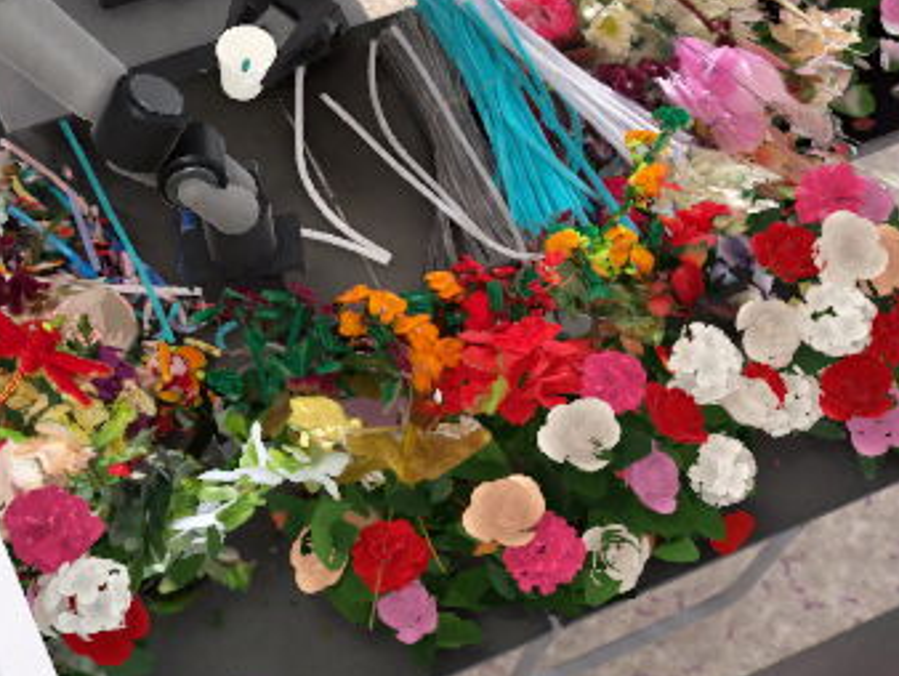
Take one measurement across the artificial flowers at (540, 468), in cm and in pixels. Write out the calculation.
Physical size ≈ 42.4 cm
Opposite edges: (290, 553), (784, 386)
Size in pixels = √((784 − 290)² + (553 − 386)²) = 521 px
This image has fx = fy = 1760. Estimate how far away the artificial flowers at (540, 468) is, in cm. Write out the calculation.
Distance = focal length × physical size / size in pixels = 1760 × 42.4 / 521 = 143.2 cm
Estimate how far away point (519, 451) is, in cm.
147.4
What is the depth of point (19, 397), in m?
1.40
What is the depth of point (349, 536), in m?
1.32
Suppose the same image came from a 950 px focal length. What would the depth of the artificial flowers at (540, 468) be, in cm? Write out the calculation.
Distance = focal length × physical size / size in pixels = 950 × 42.4 / 521 = 77.3 cm
